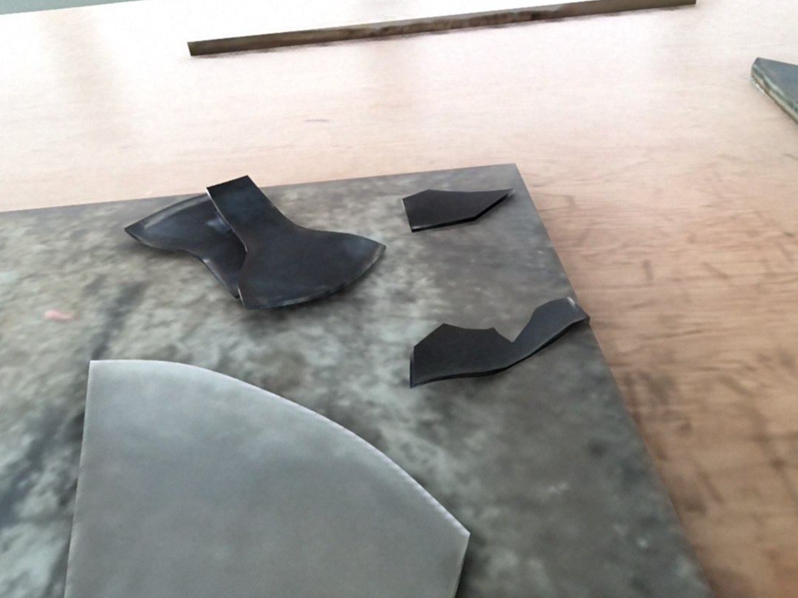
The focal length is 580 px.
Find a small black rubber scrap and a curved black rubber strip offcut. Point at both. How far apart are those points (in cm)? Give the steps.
Small black rubber scrap: pixel (427, 215), depth ≈ 24.1 cm
Curved black rubber strip offcut: pixel (467, 360), depth ≈ 16.4 cm
Difference across the image ≈ 4.5 cm
Depth difference = 24.1 − 16.4 = 7.7 cm
Straight-line distance = √(difference across the image² + depth difference²) = √(4.5² + 7.7²) = 8.9 cm
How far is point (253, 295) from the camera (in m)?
0.196
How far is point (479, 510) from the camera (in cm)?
13.1
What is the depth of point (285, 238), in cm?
22.8
